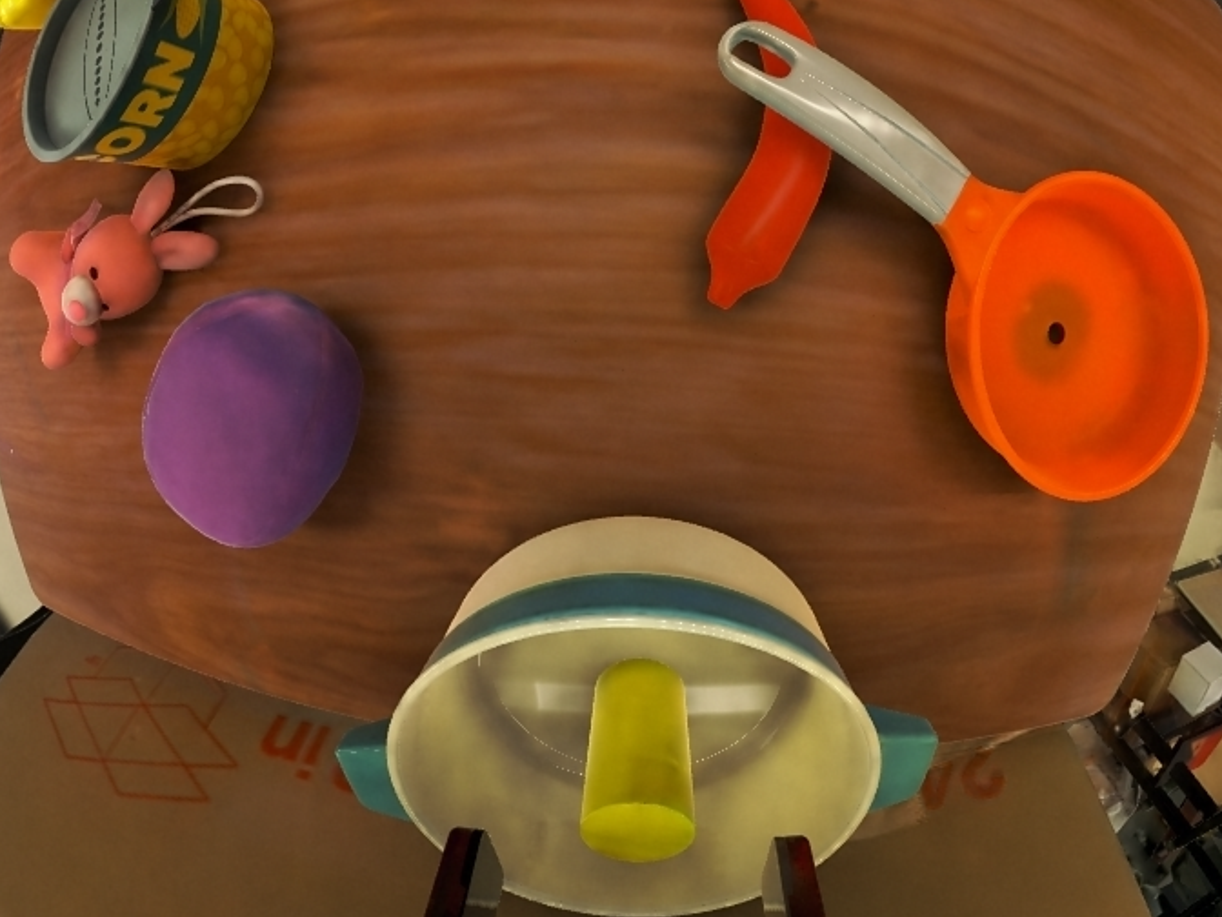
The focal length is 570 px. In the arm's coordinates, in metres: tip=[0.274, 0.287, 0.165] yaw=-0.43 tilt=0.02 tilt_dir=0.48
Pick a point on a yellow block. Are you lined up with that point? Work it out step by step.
Yellow block: at (661, 814)
Spot straight below the gripper: (636, 640)
Gap right in the image ≈ 0.007 m
Gap up in the image ≈ -0.012 m
Image right, in the arm's axes = (cos(yaw), sin(yaw)) = (cos(-0.43), sin(-0.43)) = (0.909, -0.417)
Image up, in the arm's axes = (-sin(yaw), cos(yaw)) = (0.417, 0.909)
Move = gap right × image right + gap up × image up = 0.007 × (0.909, -0.417) + (-0.012) × (0.417, 0.909) = (0.001, -0.014) m
New position = tip + move = (0.274, 0.287) + (0.001, -0.014) = (0.275, 0.273) m
Distance to move = √(0.001² + (-0.014)²) = 0.014 m
Lined up (within 0.02 m)? 0.014 < 0.02, so yes
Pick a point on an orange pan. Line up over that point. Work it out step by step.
Orange pan: at (1111, 341)
Spot straight below the gripper: (636, 640)
Gap right in the image ≈ 0.150 m
Gap up in the image ≈ 0.100 m
Image right, in the arm's axes = (cos(yaw), sin(yaw)) = (cos(-0.43), sin(-0.43)) = (0.909, -0.417)
Image up, in the arm's axes = (-sin(yaw), cos(yaw)) = (0.417, 0.909)
Move = gap right × image right + gap up × image up = 0.150 × (0.909, -0.417) + 0.100 × (0.417, 0.909) = (0.178, 0.028) m
New position = tip + move = (0.274, 0.287) + (0.178, 0.028) = (0.452, 0.315) m
Distance to move = √(0.178² + 0.028²) = 0.180 m
Lined up already (within 0.02 m)? 0.180 ≥ 0.02, so no
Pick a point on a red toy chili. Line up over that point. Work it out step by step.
Red toy chili: at (748, 222)
Spot straight below the gripper: (636, 640)
Gap right in the image ≈ 0.026 m
Gap up in the image ≈ 0.120 m
Image right, in the arm's axes = (cos(yaw), sin(yaw)) = (cos(-0.43), sin(-0.43)) = (0.909, -0.417)
Image up, in the arm's axes = (-sin(yaw), cos(yaw)) = (0.417, 0.909)
Move = gap right × image right + gap up × image up = 0.026 × (0.909, -0.417) + 0.120 × (0.417, 0.909) = (0.074, 0.098) m
New position = tip + move = (0.274, 0.287) + (0.074, 0.098) = (0.348, 0.385) m
Distance to move = √(0.074² + 0.098²) = 0.123 m
Lined up already (within 0.02 m)? 0.123 ≥ 0.02, so no
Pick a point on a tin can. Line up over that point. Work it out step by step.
Tin can: at (177, 70)
Spot straight below the gripper: (636, 640)
Gap right in the image ≈ -0.115 m
Gap up in the image ≈ 0.174 m
Image right, in the arm's axes = (cos(yaw), sin(yaw)) = (cos(-0.43), sin(-0.43)) = (0.909, -0.417)
Image up, in the arm's axes = (-sin(yaw), cos(yaw)) = (0.417, 0.909)
Move = gap right × image right + gap up × image up = -0.115 × (0.909, -0.417) + 0.174 × (0.417, 0.909) = (-0.032, 0.206) m
New position = tip + move = (0.274, 0.287) + (-0.032, 0.206) = (0.242, 0.493) m
Distance to move = √((-0.032)² + 0.206²) = 0.208 m
Lined up already (within 0.02 m)? 0.208 ≥ 0.02, so no
